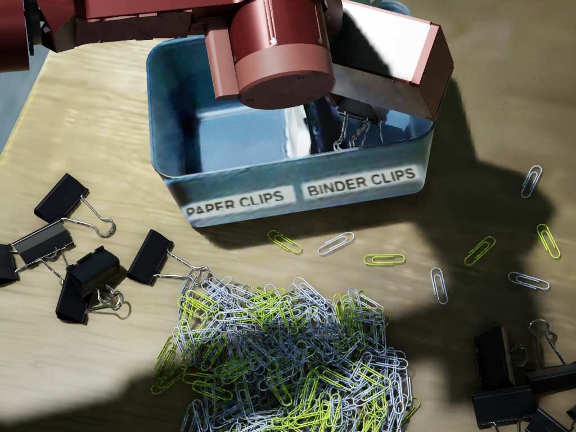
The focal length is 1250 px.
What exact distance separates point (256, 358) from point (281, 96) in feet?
0.94

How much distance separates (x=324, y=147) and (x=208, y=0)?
371mm

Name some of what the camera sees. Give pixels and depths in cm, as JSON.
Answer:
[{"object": "binder clip", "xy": [352, 107], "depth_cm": 98.6}]

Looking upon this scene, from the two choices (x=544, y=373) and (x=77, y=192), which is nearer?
(x=544, y=373)

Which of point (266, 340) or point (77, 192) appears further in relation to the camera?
point (77, 192)

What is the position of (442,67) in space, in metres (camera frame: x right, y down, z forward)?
(0.105, -0.101, 0.845)

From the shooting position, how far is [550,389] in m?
0.89

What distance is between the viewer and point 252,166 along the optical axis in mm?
905

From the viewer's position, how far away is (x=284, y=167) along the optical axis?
36.02 inches

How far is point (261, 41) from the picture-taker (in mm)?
651

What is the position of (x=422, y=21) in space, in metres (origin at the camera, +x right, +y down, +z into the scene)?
(0.087, -0.126, 0.807)

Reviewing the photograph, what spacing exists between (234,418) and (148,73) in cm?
27.1

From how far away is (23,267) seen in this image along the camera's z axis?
0.99m

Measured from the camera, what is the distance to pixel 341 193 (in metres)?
0.97

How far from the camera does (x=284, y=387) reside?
899 millimetres

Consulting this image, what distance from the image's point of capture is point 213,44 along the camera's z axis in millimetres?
666

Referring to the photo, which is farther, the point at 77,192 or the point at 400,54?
the point at 77,192

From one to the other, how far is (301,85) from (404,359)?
1.007ft
